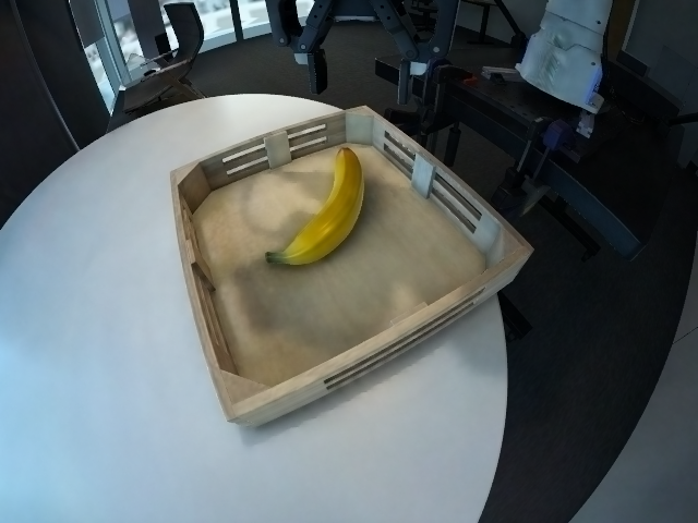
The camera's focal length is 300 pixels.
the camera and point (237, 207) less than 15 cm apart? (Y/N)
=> N
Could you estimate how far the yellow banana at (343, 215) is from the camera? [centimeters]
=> 28.5
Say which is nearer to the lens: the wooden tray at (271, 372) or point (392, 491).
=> point (392, 491)
